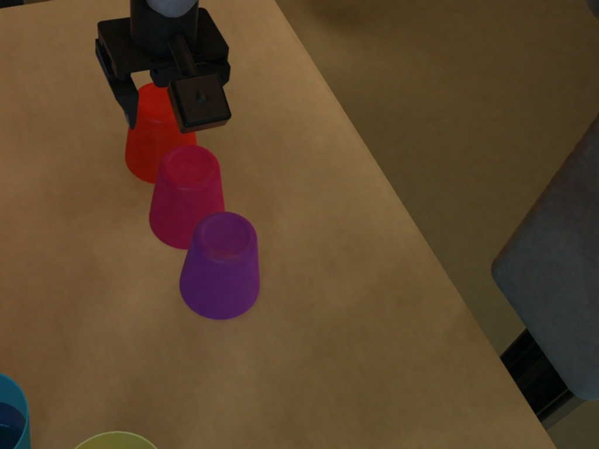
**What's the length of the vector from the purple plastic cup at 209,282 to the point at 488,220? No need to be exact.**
~4 feet

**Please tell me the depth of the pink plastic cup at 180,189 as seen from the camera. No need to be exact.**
~2 feet

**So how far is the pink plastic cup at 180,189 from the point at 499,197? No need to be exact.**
~4 feet

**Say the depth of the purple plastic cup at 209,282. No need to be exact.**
~2 feet

